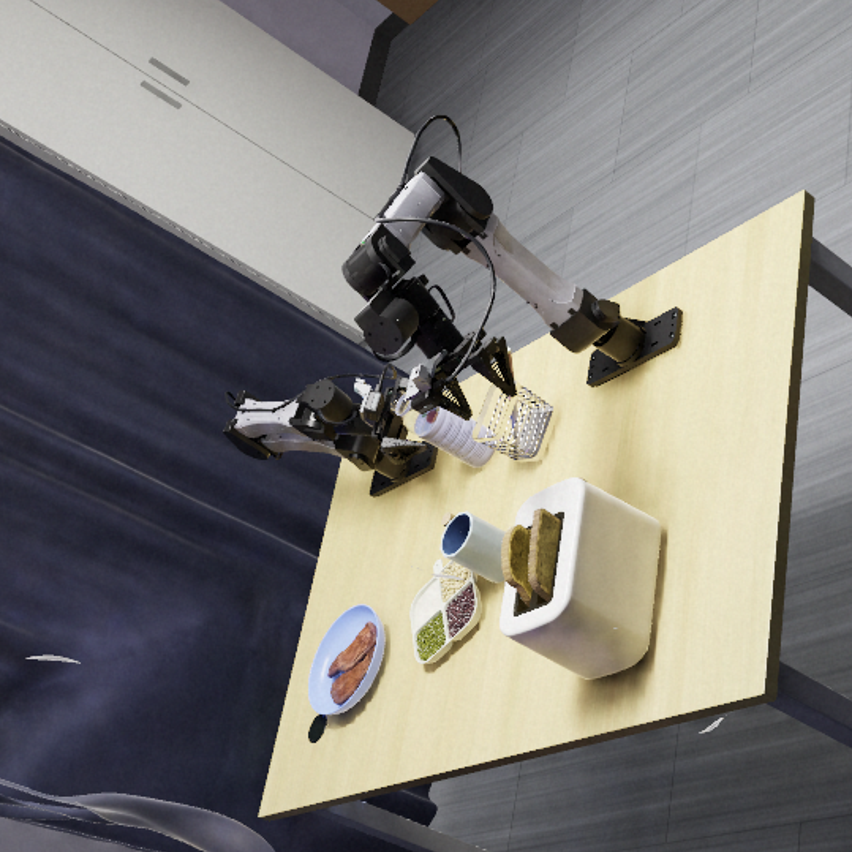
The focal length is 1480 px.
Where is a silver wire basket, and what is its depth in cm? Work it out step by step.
Pixel: (530, 440)
Edge pixels: (500, 453), (531, 392)
Apparent size = sqrt((531 - 500)^2 + (453 - 392)^2) = 68 px
True size: about 11.4 cm
Distance from the camera = focal length * true size / apparent size = 1480 * 11.4 / 68 = 248.1 cm
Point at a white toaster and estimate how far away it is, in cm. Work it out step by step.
Pixel: (609, 542)
Edge pixels: (568, 670), (597, 487)
Apparent size = sqrt((597 - 568)^2 + (670 - 487)^2) = 185 px
True size: about 25.9 cm
Distance from the camera = focal length * true size / apparent size = 1480 * 25.9 / 185 = 207.2 cm
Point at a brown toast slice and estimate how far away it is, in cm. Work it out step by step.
Pixel: (539, 574)
Edge pixels: (537, 594), (547, 510)
Apparent size = sqrt((547 - 537)^2 + (594 - 510)^2) = 85 px
True size: about 12.1 cm
Distance from the camera = focal length * true size / apparent size = 1480 * 12.1 / 85 = 210.7 cm
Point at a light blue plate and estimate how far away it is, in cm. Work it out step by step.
Pixel: (342, 637)
Edge pixels: (320, 714), (373, 609)
Apparent size = sqrt((373 - 320)^2 + (714 - 609)^2) = 118 px
True size: about 21.2 cm
Distance from the camera = focal length * true size / apparent size = 1480 * 21.2 / 118 = 265.9 cm
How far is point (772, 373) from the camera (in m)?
2.08
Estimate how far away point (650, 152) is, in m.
4.08
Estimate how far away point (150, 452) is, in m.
3.47
